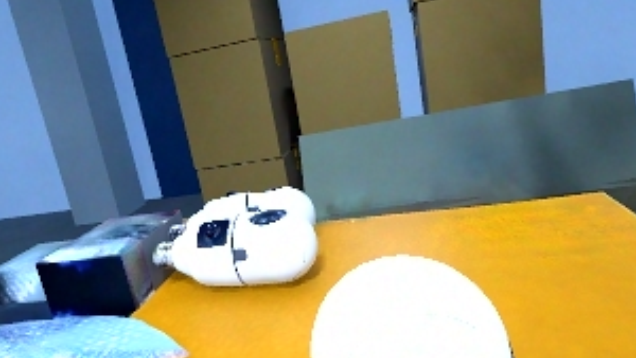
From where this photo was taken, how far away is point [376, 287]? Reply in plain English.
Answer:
Its depth is about 158 mm.
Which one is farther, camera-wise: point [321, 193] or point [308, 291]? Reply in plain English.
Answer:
I think point [321, 193].
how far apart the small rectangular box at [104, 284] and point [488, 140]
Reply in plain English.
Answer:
908 mm or so.
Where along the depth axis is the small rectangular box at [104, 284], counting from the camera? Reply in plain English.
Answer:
Roughly 434 mm from the viewpoint.
